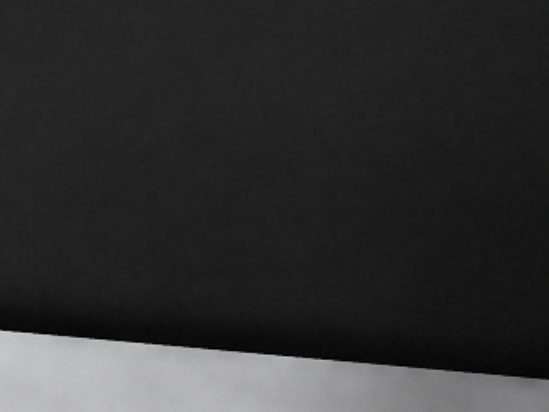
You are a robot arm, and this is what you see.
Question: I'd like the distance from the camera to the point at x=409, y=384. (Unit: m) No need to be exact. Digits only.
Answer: 0.13

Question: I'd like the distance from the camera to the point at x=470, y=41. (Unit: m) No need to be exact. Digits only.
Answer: 0.15

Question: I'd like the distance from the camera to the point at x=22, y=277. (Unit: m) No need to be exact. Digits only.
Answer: 0.14

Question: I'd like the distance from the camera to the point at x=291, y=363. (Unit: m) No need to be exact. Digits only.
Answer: 0.13

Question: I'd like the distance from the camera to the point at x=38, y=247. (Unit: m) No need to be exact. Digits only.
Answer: 0.14

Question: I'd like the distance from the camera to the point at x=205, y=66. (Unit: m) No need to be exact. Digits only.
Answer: 0.14

